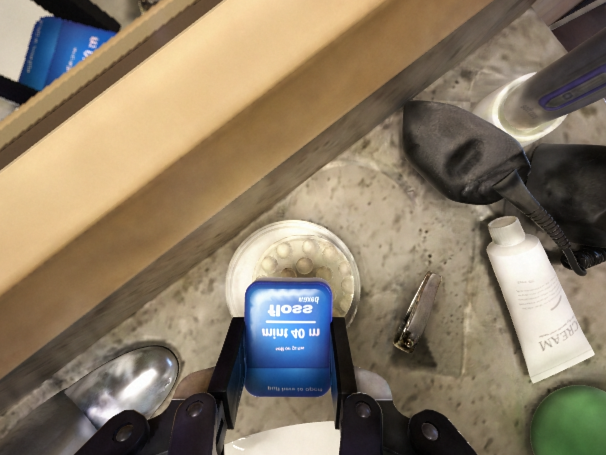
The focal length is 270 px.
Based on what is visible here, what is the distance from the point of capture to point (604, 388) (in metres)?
0.188

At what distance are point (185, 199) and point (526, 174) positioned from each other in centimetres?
17.9

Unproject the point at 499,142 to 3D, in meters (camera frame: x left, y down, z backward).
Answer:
(-0.111, -0.048, -0.150)

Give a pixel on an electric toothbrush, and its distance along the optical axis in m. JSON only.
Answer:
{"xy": [605, 50], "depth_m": 0.111}

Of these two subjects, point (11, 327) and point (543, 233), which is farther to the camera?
point (543, 233)

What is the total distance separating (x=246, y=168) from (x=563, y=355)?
0.770 ft

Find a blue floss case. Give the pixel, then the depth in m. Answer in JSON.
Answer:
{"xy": [298, 323], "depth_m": 0.119}

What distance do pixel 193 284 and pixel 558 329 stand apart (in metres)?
0.243

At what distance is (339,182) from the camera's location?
19.2 centimetres

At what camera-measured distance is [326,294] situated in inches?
4.70

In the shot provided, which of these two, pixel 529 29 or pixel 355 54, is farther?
pixel 529 29

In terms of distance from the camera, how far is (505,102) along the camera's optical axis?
0.553 ft

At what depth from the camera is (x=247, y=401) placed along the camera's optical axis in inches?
7.54

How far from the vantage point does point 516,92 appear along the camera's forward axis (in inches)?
6.35

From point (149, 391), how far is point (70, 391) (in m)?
0.055

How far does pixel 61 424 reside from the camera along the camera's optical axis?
16.2 cm

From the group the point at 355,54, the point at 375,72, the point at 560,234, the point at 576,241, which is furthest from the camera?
the point at 576,241

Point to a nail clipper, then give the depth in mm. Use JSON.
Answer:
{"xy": [418, 310], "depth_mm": 178}

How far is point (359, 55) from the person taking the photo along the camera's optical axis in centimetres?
7.1

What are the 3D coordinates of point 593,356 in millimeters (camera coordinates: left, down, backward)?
(-206, 91, -188)

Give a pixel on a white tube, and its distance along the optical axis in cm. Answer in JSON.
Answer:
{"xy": [554, 331], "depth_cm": 17.0}
